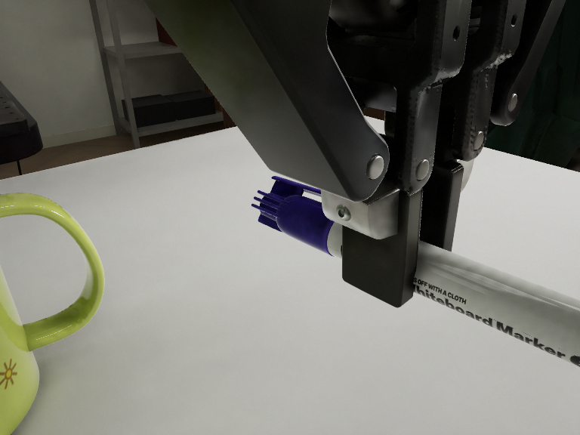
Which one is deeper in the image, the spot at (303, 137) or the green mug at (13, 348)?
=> the green mug at (13, 348)
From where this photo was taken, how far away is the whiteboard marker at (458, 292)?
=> roughly 125mm
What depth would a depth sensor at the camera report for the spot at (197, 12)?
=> roughly 72mm
